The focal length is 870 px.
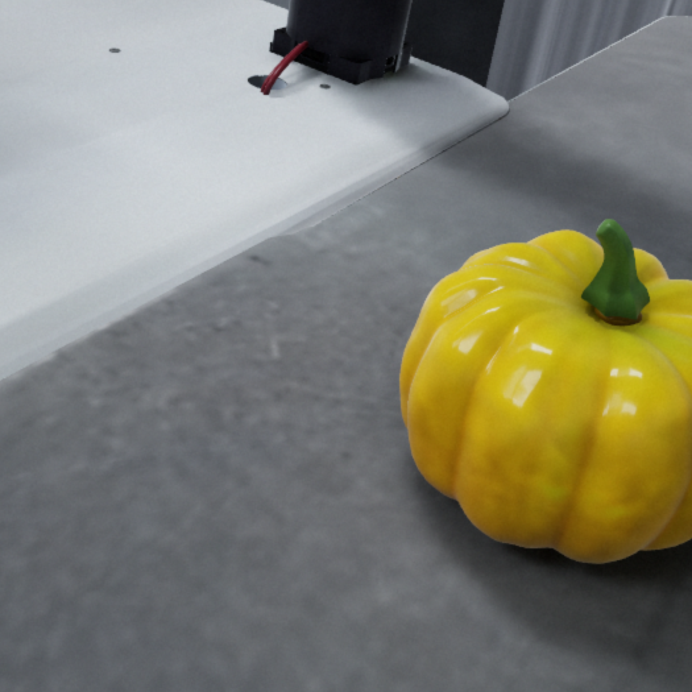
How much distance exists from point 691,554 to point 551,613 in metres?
0.04

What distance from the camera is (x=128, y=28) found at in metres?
0.45

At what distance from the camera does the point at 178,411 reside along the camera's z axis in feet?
0.75

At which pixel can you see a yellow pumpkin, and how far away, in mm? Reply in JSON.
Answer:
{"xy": [613, 374], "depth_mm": 172}

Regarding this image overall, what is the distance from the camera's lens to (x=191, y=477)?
0.684 feet

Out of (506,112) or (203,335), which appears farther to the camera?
(506,112)

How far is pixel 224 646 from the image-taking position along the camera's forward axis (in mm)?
172

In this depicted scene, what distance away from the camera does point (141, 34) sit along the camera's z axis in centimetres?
44.5

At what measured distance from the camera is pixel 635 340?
179 mm

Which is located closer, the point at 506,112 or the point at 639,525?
the point at 639,525

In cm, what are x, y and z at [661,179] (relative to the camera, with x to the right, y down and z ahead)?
(14.3, -7.6, 39.7)

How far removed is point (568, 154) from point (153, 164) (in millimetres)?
193

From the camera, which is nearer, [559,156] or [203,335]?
[203,335]

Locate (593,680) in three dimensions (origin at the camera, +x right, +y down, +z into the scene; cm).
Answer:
(5.0, 6.8, 17.5)

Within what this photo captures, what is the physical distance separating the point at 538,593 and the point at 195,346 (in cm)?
11.8

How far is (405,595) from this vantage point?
18.7 centimetres

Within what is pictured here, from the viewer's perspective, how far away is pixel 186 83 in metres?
0.40

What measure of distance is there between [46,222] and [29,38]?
0.565 ft
